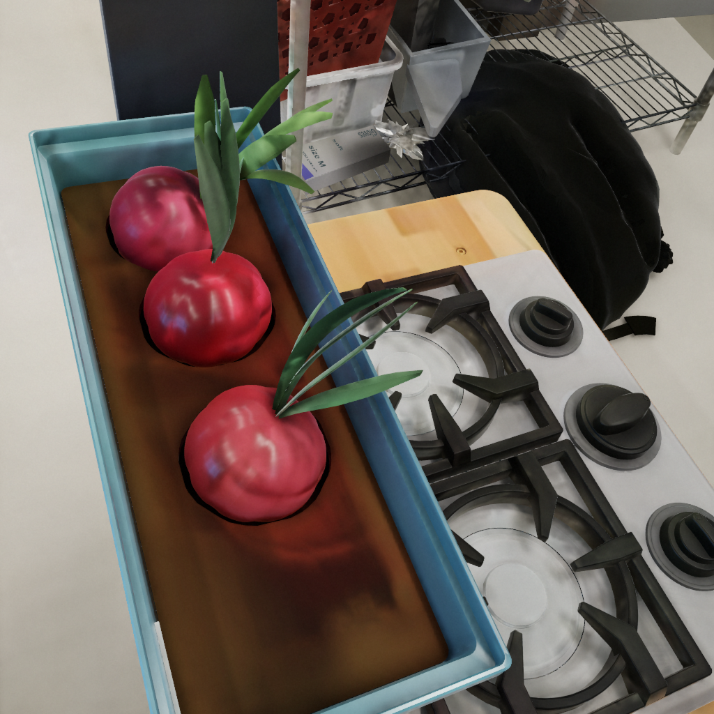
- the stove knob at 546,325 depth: 463 mm
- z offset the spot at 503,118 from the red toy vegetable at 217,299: 1035 mm
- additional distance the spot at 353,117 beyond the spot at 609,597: 866 mm
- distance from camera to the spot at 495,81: 1417 mm
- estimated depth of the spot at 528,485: 395 mm
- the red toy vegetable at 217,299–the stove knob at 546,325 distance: 259 mm
